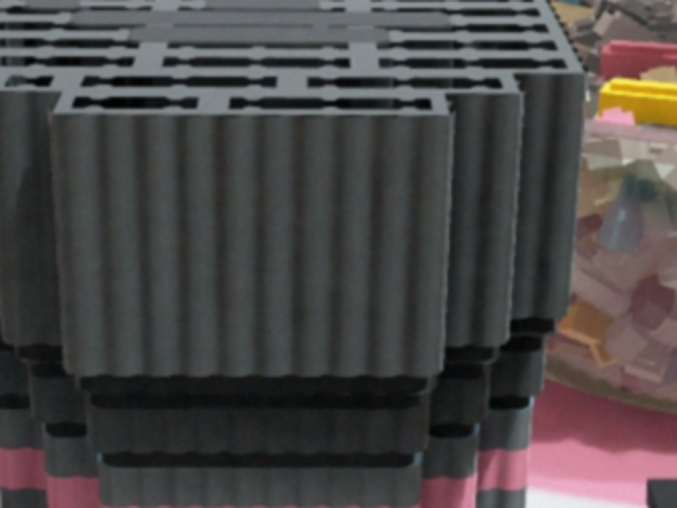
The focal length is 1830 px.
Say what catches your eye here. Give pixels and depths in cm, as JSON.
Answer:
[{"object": "hollow toy brick structure", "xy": [258, 371], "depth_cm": 16.9}]

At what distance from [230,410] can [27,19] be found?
0.152ft

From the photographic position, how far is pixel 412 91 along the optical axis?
16.7 cm

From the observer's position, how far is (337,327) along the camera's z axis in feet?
0.548

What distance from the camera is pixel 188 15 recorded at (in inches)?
7.60

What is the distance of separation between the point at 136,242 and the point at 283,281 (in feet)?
0.045

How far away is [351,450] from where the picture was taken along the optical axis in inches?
7.39

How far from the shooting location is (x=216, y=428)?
186 millimetres

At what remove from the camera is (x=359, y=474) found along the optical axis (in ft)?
0.645

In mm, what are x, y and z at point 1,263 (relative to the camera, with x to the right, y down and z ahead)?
(-32, 1, 172)

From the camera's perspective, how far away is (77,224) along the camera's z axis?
16.3 cm

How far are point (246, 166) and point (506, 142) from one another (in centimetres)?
2.5

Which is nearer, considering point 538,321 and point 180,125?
point 180,125

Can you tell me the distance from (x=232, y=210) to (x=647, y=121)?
0.561ft

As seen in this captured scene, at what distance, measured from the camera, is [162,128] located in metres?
0.159

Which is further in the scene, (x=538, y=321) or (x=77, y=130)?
(x=538, y=321)

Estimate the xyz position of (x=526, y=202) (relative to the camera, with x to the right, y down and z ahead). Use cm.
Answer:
(1.8, -0.5, 17.7)

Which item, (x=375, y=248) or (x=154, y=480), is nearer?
(x=375, y=248)
